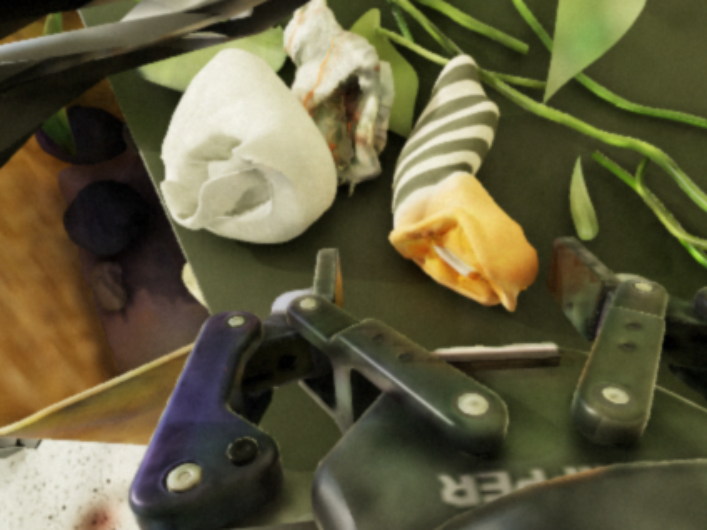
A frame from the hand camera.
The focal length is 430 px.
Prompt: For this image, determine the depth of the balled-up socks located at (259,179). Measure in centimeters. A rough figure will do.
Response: 18 centimeters

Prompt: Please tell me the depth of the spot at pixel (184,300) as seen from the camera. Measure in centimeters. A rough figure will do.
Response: 40 centimeters

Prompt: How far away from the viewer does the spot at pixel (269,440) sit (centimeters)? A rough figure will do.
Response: 8 centimeters

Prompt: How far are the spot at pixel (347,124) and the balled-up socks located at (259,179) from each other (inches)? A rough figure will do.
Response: 2 inches

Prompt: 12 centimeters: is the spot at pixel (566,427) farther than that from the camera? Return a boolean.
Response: false

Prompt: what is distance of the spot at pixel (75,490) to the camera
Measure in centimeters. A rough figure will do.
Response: 152 centimeters

